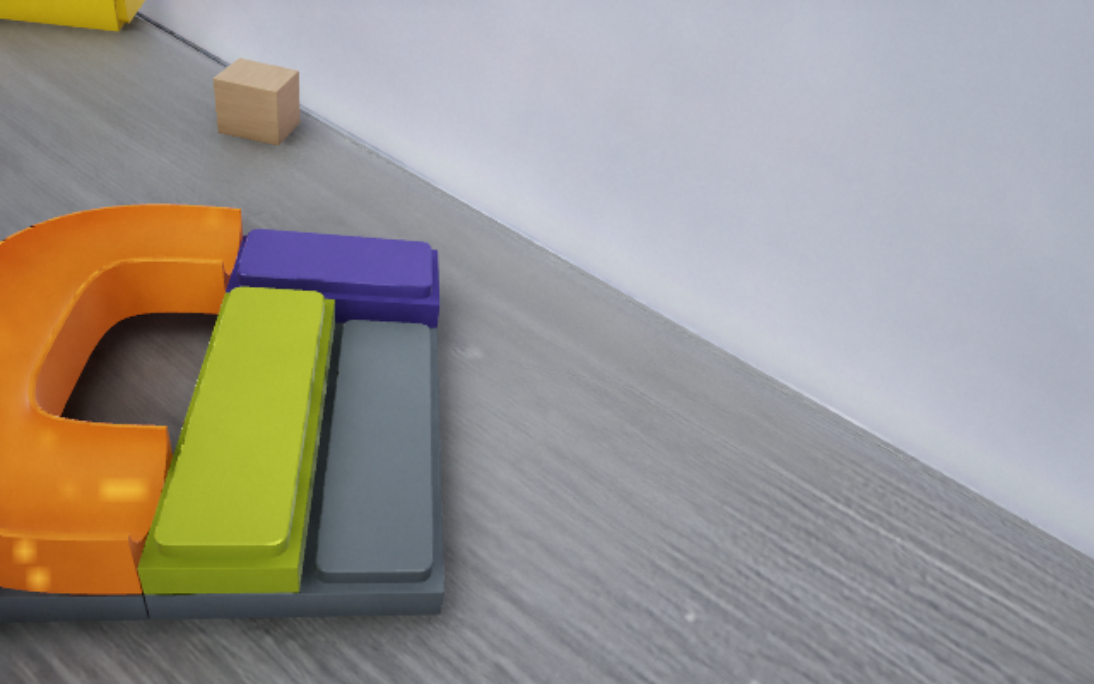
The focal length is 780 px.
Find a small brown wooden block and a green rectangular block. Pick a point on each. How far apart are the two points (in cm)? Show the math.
Small brown wooden block: pixel (269, 103), depth: about 33.5 cm
Green rectangular block: pixel (253, 462), depth: about 17.9 cm
Difference in the image plane: about 14.1 cm
Depth difference = 33.5 - 17.9 = 15.6 cm
Distance = sqrt(difference in the image plane^2 + depth difference^2) = sqrt(14.1^2 + 15.6^2) = 21.0 cm
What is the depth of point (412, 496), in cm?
19.2
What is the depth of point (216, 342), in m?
0.208
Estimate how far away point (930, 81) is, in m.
0.241
